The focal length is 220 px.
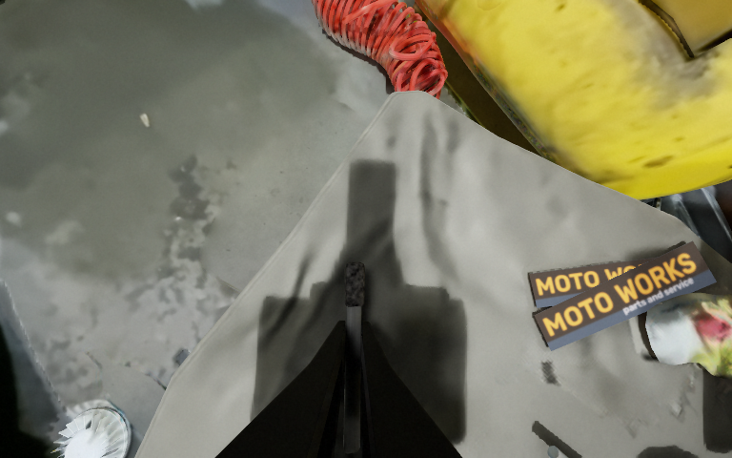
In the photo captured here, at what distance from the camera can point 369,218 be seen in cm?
12.4

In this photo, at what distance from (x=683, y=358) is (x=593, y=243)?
6.9 centimetres

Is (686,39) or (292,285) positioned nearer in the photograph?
(292,285)

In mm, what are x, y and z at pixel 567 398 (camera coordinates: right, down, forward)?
(105, 88, 115)

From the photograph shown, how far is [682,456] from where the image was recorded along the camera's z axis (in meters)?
0.112

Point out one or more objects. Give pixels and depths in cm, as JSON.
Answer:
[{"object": "small brush", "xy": [351, 429], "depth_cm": 9.4}]

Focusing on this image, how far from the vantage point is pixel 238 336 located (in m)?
0.112

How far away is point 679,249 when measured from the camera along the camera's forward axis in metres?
0.124

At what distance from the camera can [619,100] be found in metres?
0.257

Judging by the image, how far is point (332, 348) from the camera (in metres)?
0.074

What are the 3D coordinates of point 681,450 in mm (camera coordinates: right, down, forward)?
(161, 113, 113)

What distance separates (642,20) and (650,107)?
0.086 meters

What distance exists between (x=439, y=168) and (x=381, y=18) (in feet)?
1.546

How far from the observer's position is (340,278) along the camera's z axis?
118 millimetres

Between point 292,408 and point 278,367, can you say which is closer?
point 292,408

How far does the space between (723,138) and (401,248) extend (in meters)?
0.367

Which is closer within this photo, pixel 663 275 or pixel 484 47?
pixel 663 275

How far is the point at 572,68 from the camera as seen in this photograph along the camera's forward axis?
27.1 cm
